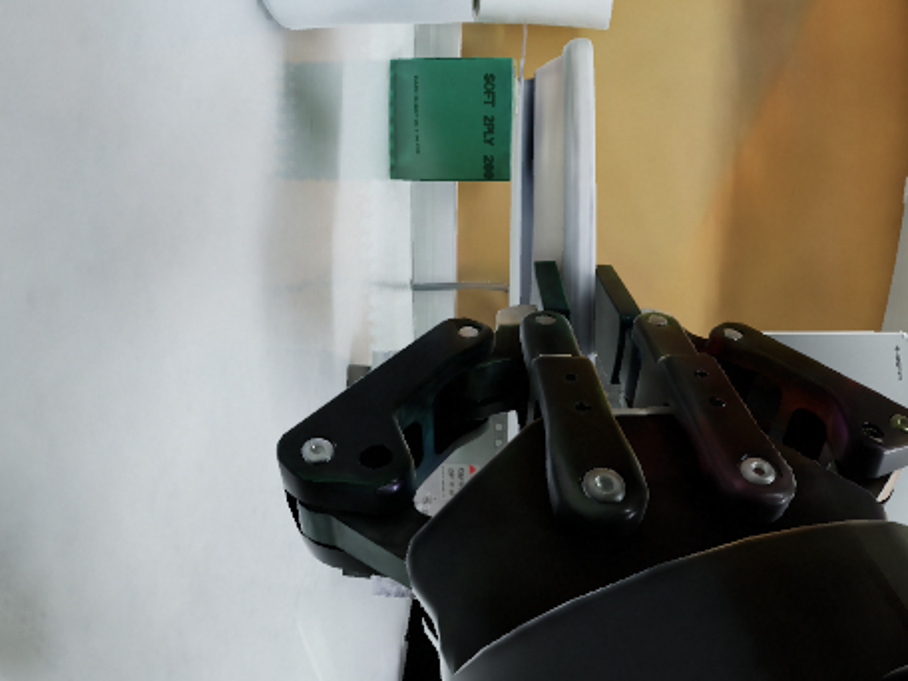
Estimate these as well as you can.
Aiming the tool tip at the green tissue box seen at 439,98 without moving forward requires 6 cm left and 3 cm up.
In the wrist camera image, pointing straight at the white paper towel roll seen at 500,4 requires the gripper to move up.
The green tissue box seen at 439,98 is at a depth of 47 cm.
